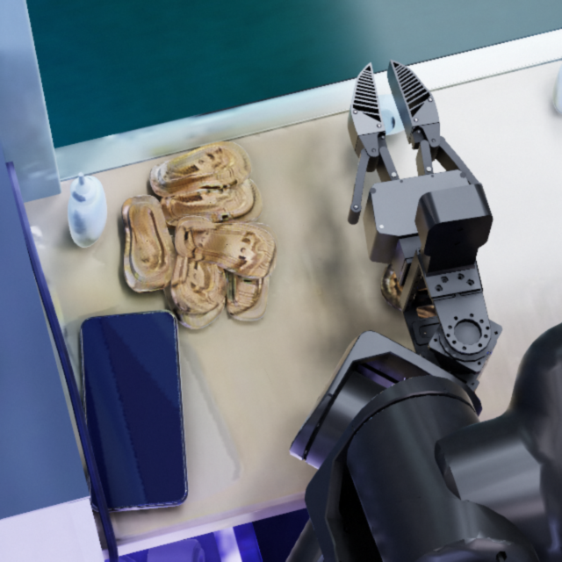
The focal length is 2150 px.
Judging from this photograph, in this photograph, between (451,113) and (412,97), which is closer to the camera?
(412,97)

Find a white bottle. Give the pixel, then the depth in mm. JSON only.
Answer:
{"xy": [82, 224], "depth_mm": 1715}

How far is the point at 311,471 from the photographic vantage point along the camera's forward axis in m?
1.70

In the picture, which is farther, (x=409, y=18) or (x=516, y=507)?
(x=409, y=18)

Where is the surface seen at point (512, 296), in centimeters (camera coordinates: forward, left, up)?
(175.3, -18.8, -1.3)

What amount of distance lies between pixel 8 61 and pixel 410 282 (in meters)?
0.34

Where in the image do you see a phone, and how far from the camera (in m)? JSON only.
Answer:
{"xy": [143, 479], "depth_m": 1.681}

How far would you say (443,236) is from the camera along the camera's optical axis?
1533 mm

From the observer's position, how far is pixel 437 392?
1317 mm

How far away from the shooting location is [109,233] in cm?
176.5

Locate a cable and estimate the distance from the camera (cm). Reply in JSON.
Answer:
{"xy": [86, 444], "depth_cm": 164.9}

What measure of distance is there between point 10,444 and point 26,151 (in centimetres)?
34.8

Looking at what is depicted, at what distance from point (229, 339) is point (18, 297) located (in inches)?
12.82

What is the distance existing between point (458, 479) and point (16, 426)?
0.32 meters

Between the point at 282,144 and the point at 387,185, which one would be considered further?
the point at 282,144

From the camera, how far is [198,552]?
1938 millimetres

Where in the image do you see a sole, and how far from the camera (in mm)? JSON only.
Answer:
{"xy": [219, 163], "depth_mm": 1775}

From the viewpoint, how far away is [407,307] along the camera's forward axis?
1.67 meters

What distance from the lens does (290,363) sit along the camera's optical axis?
172.9cm

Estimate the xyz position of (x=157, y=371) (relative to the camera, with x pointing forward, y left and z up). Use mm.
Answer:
(1710, 98, -71)

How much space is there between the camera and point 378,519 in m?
1.28
